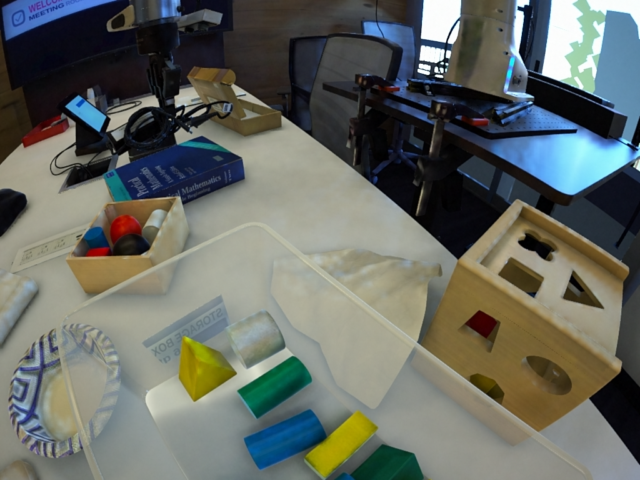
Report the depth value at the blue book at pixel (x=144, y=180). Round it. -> 49 centimetres
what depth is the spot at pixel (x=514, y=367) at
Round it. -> 18 centimetres
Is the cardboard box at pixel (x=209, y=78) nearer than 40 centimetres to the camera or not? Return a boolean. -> False
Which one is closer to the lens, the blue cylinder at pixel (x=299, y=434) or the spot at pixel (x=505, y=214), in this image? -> The blue cylinder at pixel (x=299, y=434)
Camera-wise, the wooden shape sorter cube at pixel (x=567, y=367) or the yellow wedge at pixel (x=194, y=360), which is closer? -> The wooden shape sorter cube
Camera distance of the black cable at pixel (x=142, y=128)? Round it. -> 44 centimetres
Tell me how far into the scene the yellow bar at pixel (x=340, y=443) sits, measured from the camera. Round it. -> 20 centimetres
